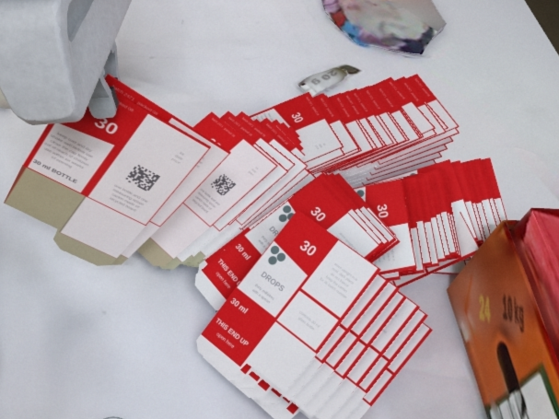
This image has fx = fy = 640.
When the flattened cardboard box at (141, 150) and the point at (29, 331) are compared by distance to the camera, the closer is the flattened cardboard box at (141, 150).
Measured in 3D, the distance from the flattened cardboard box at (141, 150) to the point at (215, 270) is 8.1 inches.
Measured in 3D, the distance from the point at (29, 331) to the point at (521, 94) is 32.5 inches.
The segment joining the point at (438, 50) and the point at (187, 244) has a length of 23.4 inches.
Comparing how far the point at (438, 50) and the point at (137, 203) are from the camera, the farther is the point at (438, 50).
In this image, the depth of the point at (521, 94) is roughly 41.1 inches.
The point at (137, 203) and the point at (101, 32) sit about 6.4 inches from each other.
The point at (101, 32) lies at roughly 17.4 inches from the camera.
